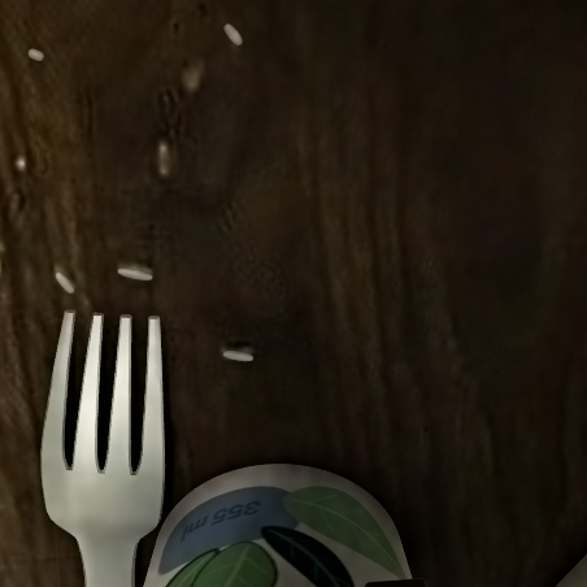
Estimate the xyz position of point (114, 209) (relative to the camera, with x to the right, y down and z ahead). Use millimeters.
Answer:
(-36, -17, 289)

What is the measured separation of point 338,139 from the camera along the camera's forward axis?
0.28 meters

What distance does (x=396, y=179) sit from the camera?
28.6 centimetres

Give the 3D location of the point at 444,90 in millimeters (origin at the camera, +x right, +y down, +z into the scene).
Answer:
(29, -39, 277)

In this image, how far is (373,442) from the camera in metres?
0.32

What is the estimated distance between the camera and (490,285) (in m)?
0.30

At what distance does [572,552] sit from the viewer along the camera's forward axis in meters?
0.33

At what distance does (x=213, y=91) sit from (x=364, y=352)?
66 millimetres

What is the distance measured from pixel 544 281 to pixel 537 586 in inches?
3.31

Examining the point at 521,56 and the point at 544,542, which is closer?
the point at 521,56

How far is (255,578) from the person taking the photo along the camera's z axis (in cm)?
27.8

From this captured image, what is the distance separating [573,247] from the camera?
29.4cm

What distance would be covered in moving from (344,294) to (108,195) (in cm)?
5.3

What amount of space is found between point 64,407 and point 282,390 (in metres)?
0.05

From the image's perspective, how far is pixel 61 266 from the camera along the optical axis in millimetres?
295
